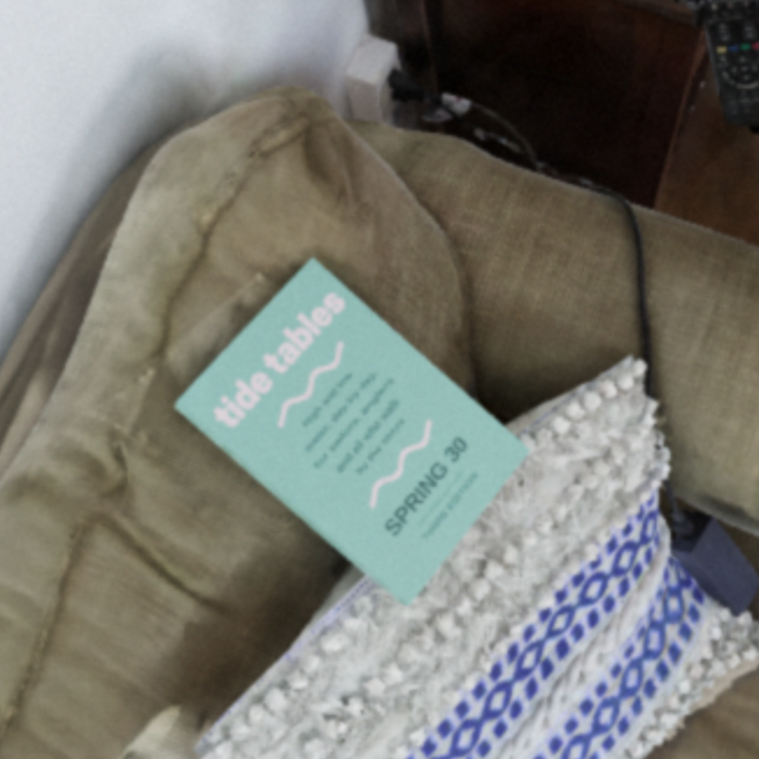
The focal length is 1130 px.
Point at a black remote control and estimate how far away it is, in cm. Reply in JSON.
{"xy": [725, 29], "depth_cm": 104.1}
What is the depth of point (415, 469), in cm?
89.3
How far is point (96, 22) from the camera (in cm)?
94.4
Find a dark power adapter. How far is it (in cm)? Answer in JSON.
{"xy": [713, 569], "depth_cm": 110.6}
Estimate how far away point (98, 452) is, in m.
0.889
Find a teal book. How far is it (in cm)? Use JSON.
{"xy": [261, 396], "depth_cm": 87.6}
